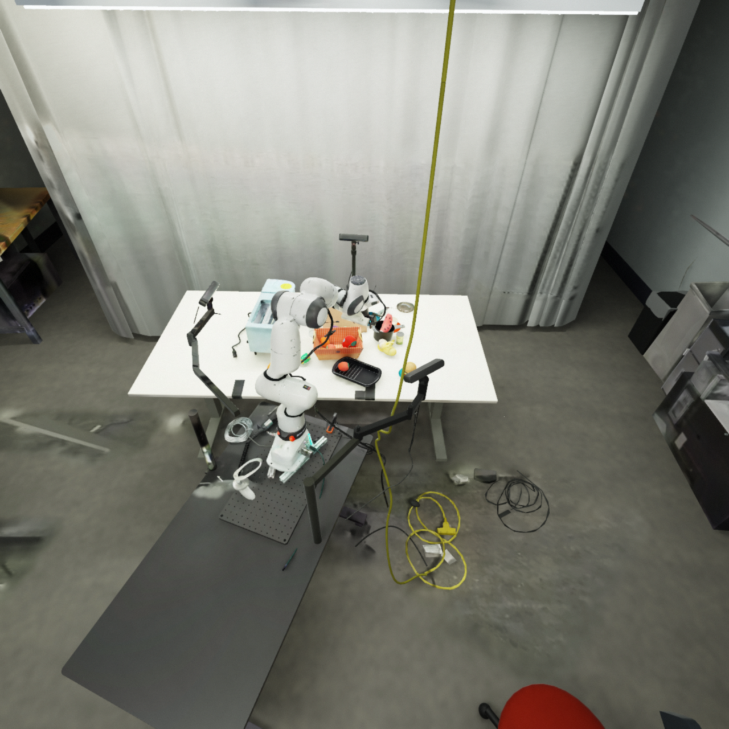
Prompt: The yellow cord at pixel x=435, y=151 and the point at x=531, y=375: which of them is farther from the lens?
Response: The point at x=531, y=375

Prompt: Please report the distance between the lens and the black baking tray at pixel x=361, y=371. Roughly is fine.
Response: 2.2 meters

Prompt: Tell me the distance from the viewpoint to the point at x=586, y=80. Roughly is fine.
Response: 2.4 meters

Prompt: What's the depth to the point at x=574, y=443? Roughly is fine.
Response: 2.8 meters

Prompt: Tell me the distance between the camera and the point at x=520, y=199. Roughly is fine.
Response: 2.9 meters

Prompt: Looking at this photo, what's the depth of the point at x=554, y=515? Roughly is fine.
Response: 2.4 meters

